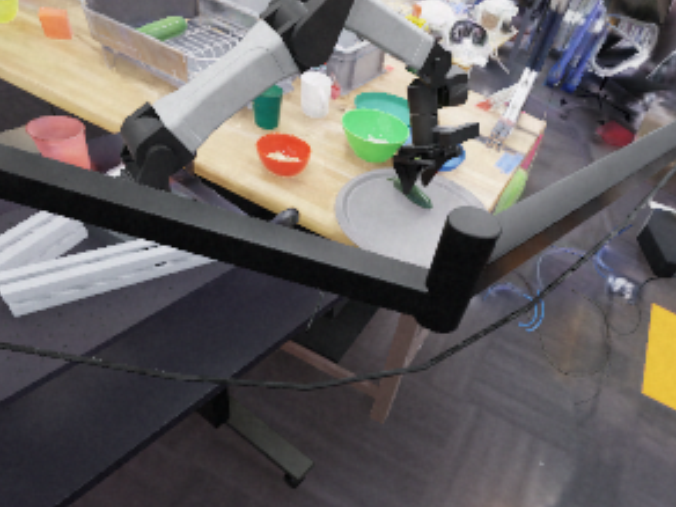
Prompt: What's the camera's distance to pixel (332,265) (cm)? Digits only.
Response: 22.3

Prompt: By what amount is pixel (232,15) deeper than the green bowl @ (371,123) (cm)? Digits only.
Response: 20.4

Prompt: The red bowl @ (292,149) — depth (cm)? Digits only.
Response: 105.7

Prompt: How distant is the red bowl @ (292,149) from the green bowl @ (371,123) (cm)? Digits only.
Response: 22.8

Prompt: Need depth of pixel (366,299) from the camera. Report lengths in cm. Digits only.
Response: 23.0

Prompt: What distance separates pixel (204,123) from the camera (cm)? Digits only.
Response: 71.2

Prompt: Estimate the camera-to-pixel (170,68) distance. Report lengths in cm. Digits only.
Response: 114.4

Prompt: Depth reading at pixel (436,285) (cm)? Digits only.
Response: 20.9

